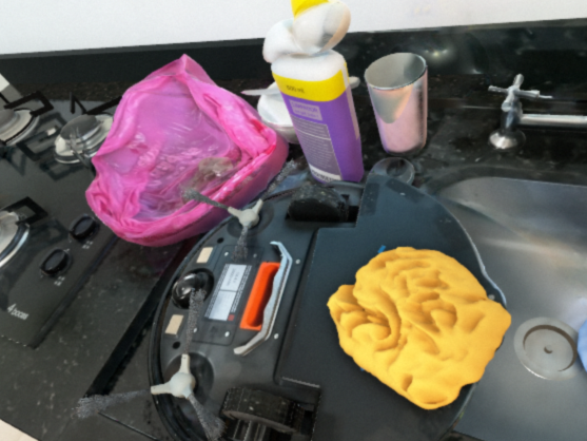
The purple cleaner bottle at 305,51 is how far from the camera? Approximately 43.8 centimeters.
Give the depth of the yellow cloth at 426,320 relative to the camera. It's roughly 33.3 centimeters from the lens.
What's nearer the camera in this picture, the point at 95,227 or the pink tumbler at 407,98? The nearer one is the pink tumbler at 407,98.
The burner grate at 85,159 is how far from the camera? 73.7 centimeters or so.
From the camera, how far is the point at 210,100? Somewhere near 60.1 centimeters.
